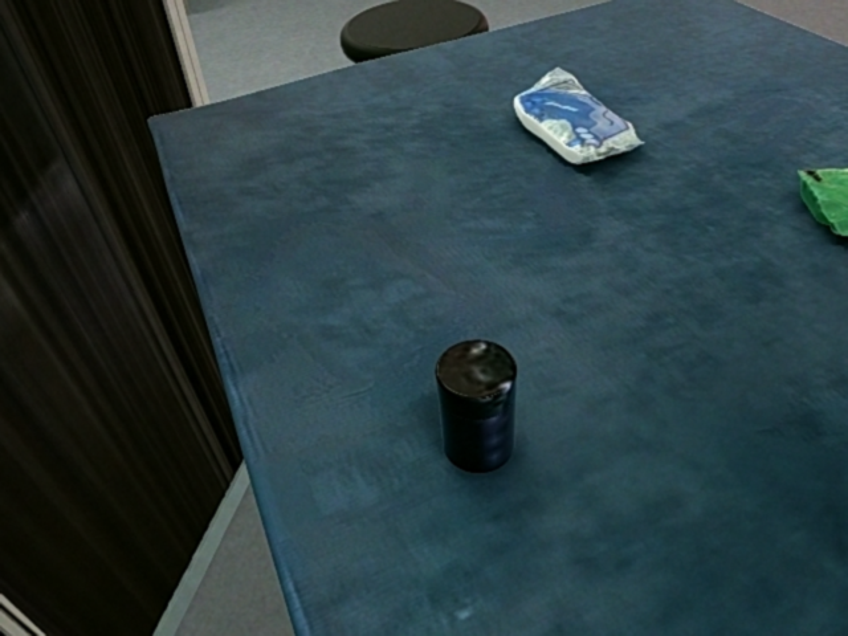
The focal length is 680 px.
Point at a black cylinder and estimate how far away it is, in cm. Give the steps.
Location: (492, 435)
Edges: (442, 437), (515, 432)
Size in pixels = √((515 - 442)² + (437 - 432)²) = 73 px
Actual size ≈ 3.4 cm
Distance = focal length × actual size / size in pixels = 680 × 3.4 / 73 = 31.7 cm
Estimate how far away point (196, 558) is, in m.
1.030
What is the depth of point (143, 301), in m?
0.847
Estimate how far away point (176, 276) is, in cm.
90.8
